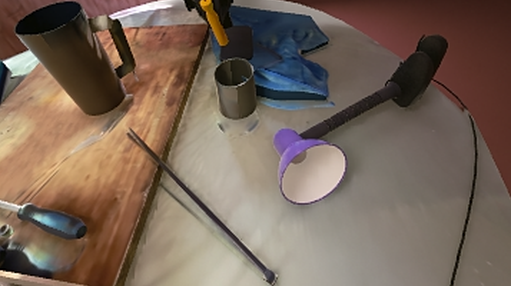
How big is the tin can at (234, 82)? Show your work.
True span ≈ 12.0 cm
Edge pixels: (232, 58), (239, 118)
Span in pixels = √((239 - 232)² + (118 - 58)²) = 60 px
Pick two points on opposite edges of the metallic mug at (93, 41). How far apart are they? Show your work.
True span ≈ 15.5 cm
Edge pixels: (52, 77), (118, 20)
Span in pixels = √((118 - 52)² + (77 - 20)²) = 87 px
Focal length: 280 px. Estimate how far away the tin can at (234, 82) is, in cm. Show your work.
Distance from the camera = focal length × true span / span in pixels = 280 × 12.0 / 60 = 56.0 cm
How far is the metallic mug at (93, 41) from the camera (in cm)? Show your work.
Distance from the camera = focal length × true span / span in pixels = 280 × 15.5 / 87 = 49.9 cm
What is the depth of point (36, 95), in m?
0.67
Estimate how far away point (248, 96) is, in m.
0.54
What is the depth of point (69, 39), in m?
0.47
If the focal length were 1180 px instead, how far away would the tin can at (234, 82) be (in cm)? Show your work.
Distance from the camera = focal length × true span / span in pixels = 1180 × 12.0 / 60 = 236.0 cm
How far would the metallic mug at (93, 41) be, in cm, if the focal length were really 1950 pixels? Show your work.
Distance from the camera = focal length × true span / span in pixels = 1950 × 15.5 / 87 = 347.4 cm
